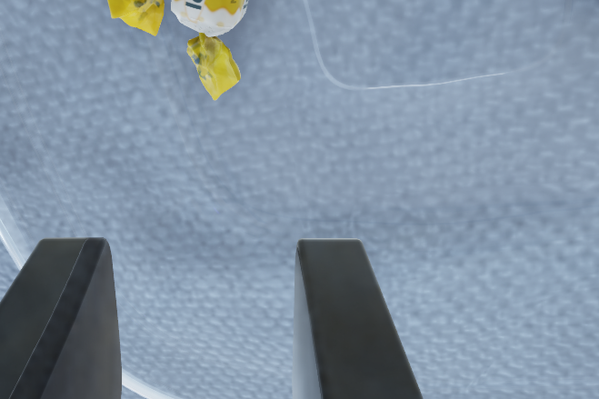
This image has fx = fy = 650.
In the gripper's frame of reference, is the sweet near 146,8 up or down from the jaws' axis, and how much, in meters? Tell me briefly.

Target offset 0.026 meters up.

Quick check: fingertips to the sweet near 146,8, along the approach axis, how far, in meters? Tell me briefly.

About 0.087 meters along the axis.

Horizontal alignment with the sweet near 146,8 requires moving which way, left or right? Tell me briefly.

It's left for the sweet near 146,8.

